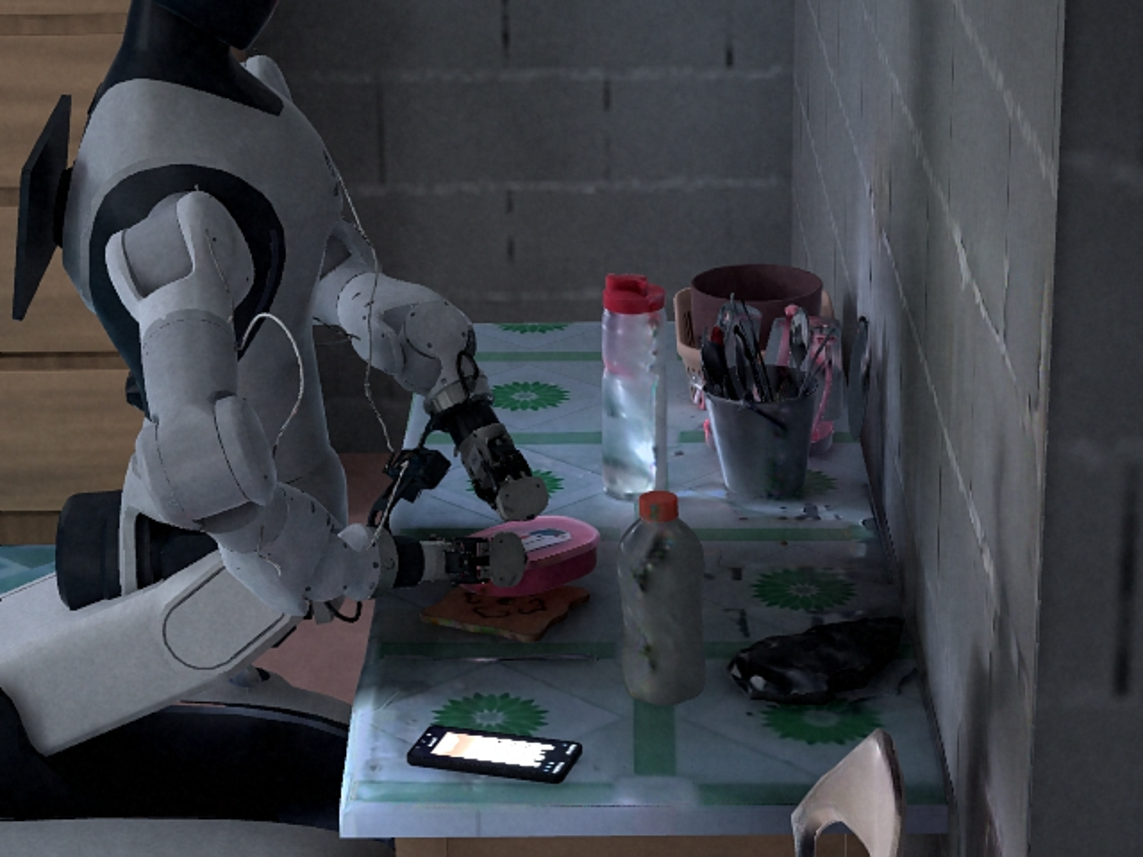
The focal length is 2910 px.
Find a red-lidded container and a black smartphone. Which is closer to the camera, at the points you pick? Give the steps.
Red-lidded container: at (629, 370), depth ≈ 344.9 cm
Black smartphone: at (499, 759), depth ≈ 283.0 cm
Comparison: 283.0 < 344.9
Closer: black smartphone
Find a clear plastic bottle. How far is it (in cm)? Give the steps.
Position in the image: (667, 640)
Opposite edges: (660, 523), (660, 705)
Span in the image = 705 - 523 = 182 px
Real span ≈ 19.1 cm
Depth = focal length * real span / span in the image = 2910 * 19.1 / 182 = 305.4 cm
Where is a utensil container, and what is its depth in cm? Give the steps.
Position in the image: (758, 465)
Opposite edges: (704, 393), (813, 407)
Span in the image = sqrt((813 - 704)^2 + (407 - 393)^2) = 110 px
Real span ≈ 13.3 cm
Depth = focal length * real span / span in the image = 2910 * 13.3 / 110 = 351.8 cm
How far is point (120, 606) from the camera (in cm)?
328.3
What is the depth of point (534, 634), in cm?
312.0
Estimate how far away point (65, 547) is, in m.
3.311
